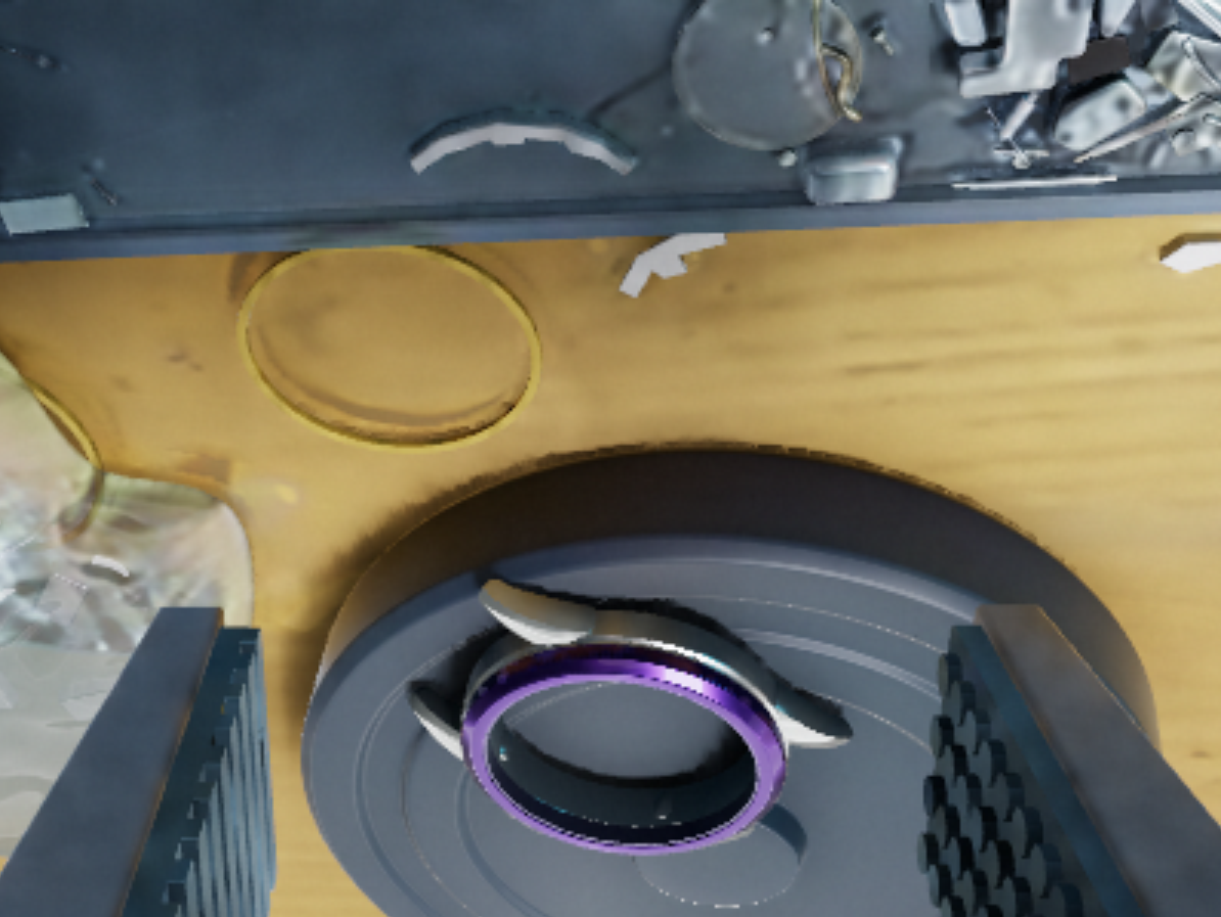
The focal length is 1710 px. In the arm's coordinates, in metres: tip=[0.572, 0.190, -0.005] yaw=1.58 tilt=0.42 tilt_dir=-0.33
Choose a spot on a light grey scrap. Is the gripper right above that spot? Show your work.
Light grey scrap: pixel (658, 256)
Spot straight below the gripper: (669, 221)
Error right in the image ~ 0.000 m
Error up in the image ~ -0.003 m
Image right, in the arm's axes = (cos(yaw), sin(yaw)) = (cos(1.58), sin(1.58)) = (-0.009, 1.000)
Image up, in the arm's axes = (-sin(yaw), cos(yaw)) = (-1.000, -0.009)
Move = error right * image right + error up * image up = 0.000 * (-0.009, 1.000) + (-0.003) * (-1.000, -0.009) = (0.003, 0.000) m
Goal = tip + move = (0.572, 0.190) + (0.003, 0.000) = (0.575, 0.190) m
Length of the move = sqrt(0.003**2 + 0.000**2) = 0.003 m
Lined up (within 0.02 m)? 0.003 < 0.02, so yes
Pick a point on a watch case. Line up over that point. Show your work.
Watch case: pixel (578, 811)
Spot straight below the gripper: (669, 221)
Error right in the image ~ -0.004 m
Error up in the image ~ -0.073 m
Image right, in the arm's axes = (cos(yaw), sin(yaw)) = (cos(1.58), sin(1.58)) = (-0.009, 1.000)
Image up, in the arm's axes = (-sin(yaw), cos(yaw)) = (-1.000, -0.009)
Move = error right * image right + error up * image up = -0.004 * (-0.009, 1.000) + (-0.073) * (-1.000, -0.009) = (0.073, -0.003) m
Goal = tip + move = (0.572, 0.190) + (0.073, -0.003) = (0.645, 0.187) m
Length of the move = sqrt(0.073**2 + (-0.003)**2) = 0.073 m
Lined up before moving (within 0.02 m)? 0.073 >= 0.02, so no
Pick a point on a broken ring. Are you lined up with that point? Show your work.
Broken ring: pixel (624, 164)
Spot straight below the gripper: (669, 221)
Error right in the image ~ -0.004 m
Error up in the image ~ 0.010 m
Image right, in the arm's axes = (cos(yaw), sin(yaw)) = (cos(1.58), sin(1.58)) = (-0.009, 1.000)
Image up, in the arm's axes = (-sin(yaw), cos(yaw)) = (-1.000, -0.009)
Move = error right * image right + error up * image up = -0.004 * (-0.009, 1.000) + 0.010 * (-1.000, -0.009) = (-0.010, -0.004) m
Goal = tip + move = (0.572, 0.190) + (-0.010, -0.004) = (0.562, 0.186) m
Length of the move = sqrt((-0.010)**2 + (-0.004)**2) = 0.011 m
Lined up (within 0.02 m)? 0.011 < 0.02, so yes
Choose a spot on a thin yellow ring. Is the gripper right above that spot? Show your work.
Thin yellow ring: pixel (489, 277)
Spot straight below the gripper: (669, 221)
Error right in the image ~ -0.018 m
Error up in the image ~ -0.008 m
Image right, in the arm's axes = (cos(yaw), sin(yaw)) = (cos(1.58), sin(1.58)) = (-0.009, 1.000)
Image up, in the arm's axes = (-sin(yaw), cos(yaw)) = (-1.000, -0.009)
Move = error right * image right + error up * image up = -0.018 * (-0.009, 1.000) + (-0.008) * (-1.000, -0.009) = (0.008, -0.018) m
Goal = tip + move = (0.572, 0.190) + (0.008, -0.018) = (0.580, 0.172) m
Length of the move = sqrt(0.008**2 + (-0.018)**2) = 0.01970 m
Lined up (within 0.02 m)? 0.01970 < 0.02, so yes
